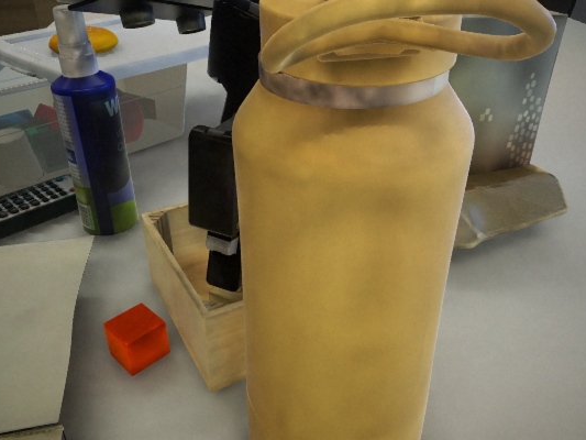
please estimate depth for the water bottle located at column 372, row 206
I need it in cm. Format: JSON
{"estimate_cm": 17.7}
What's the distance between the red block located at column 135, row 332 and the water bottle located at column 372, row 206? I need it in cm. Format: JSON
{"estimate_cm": 21.8}
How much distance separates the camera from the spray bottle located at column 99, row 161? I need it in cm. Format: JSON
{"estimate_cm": 45.0}
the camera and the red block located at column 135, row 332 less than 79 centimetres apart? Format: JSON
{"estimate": true}
